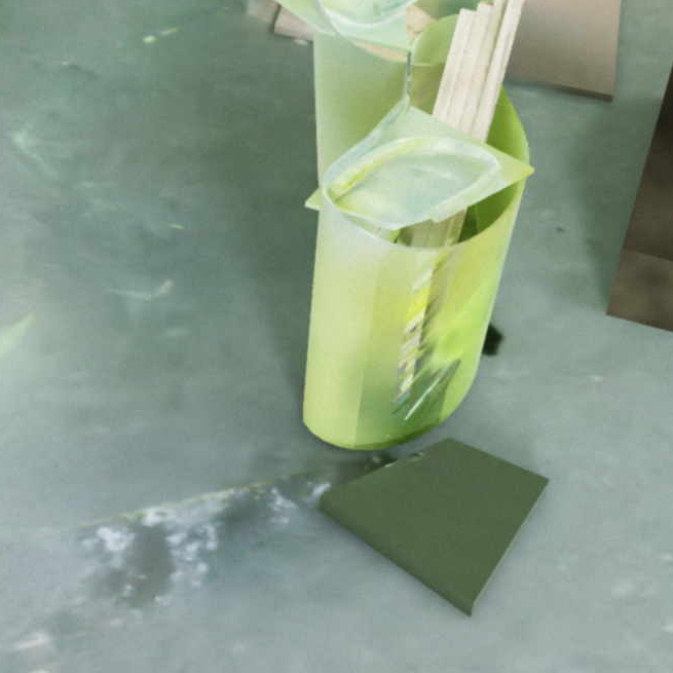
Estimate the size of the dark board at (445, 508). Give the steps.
True size ≈ 16.7 cm
Endpoints: (380, 468), (512, 549)
Apparent size = √((512 − 380)² + (549 − 468)²) = 155 px
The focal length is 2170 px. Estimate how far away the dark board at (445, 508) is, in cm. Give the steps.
Depth = focal length × true size / apparent size = 2170 × 16.7 / 155 = 233.8 cm
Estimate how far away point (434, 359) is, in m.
2.289
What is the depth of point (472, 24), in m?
2.351
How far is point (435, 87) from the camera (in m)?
2.387
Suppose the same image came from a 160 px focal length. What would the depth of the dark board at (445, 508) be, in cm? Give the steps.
Depth = focal length × true size / apparent size = 160 × 16.7 / 155 = 17.2 cm
